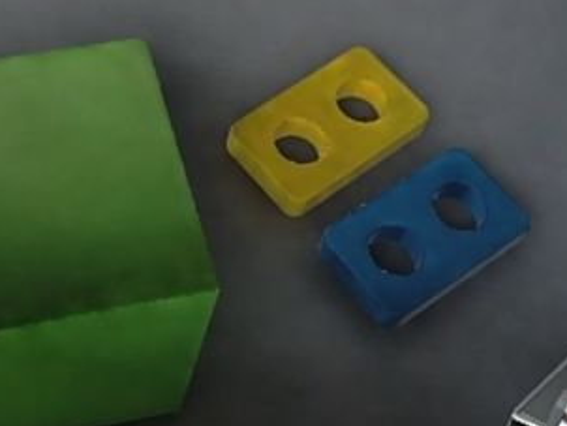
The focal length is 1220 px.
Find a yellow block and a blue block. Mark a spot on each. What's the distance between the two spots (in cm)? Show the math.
Yellow block: at (398, 115), depth ~ 29.3 cm
Blue block: at (393, 293), depth ~ 26.8 cm
Offset across the image ~ 4.1 cm
Depth offset = 29.3 - 26.8 = 2.5 cm
Distance = sqrt(offset across the image**2 + depth offset**2) = sqrt(4.1**2 + 2.5**2) = 4.8 cm
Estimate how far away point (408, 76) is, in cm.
30.9
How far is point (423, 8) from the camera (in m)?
0.321
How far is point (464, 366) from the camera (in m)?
0.269
